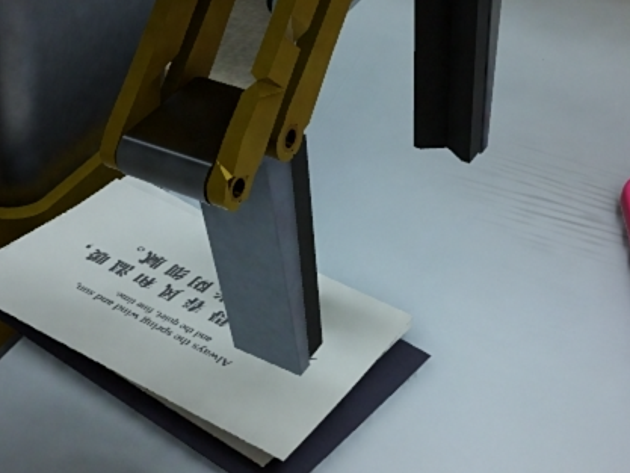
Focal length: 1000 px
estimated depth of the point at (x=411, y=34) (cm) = 60.0
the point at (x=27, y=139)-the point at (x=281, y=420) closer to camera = point at (x=281, y=420)
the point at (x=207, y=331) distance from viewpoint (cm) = 35.6
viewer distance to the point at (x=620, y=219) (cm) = 46.4
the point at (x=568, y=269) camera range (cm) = 42.7
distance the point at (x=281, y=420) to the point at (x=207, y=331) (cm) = 5.0
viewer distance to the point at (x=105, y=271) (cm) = 37.7
